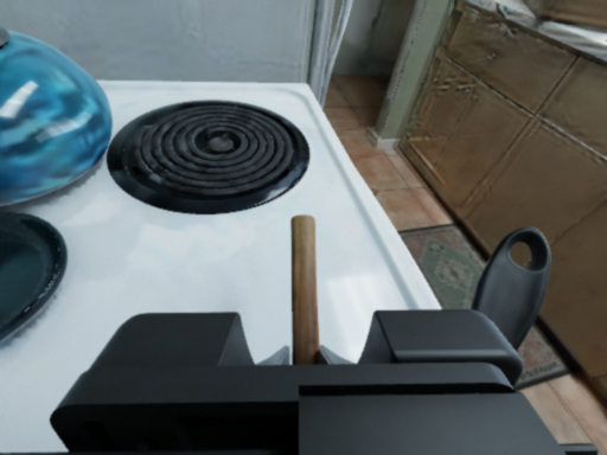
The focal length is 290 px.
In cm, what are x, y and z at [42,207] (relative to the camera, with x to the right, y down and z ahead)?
(-25.2, -1.9, 28.0)

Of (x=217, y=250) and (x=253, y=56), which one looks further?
(x=253, y=56)

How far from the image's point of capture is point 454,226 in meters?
1.636

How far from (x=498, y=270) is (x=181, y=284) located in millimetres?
231

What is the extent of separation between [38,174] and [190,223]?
129 millimetres

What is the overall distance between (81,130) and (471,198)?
1.621 meters

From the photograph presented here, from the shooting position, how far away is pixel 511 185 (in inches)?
50.41

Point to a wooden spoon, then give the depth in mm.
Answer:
[300,252], 160 mm

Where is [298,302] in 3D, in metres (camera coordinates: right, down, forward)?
(-0.003, 0.039, 0.149)

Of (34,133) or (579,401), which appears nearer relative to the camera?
(34,133)

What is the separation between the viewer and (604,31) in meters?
1.061

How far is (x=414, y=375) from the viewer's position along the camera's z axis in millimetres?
38

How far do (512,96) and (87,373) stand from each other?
5.373 feet

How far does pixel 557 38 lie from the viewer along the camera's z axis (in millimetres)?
1063

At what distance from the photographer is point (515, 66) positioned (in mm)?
1228

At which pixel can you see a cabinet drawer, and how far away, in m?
(517, 70), 1.221 m

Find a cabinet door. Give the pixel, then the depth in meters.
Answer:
(465, 154), 1.525 meters

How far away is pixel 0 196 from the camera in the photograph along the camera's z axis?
245 mm

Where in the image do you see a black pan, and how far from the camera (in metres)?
(511, 293), 0.167 metres

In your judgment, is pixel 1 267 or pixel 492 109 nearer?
pixel 1 267

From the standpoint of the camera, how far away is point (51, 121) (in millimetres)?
247
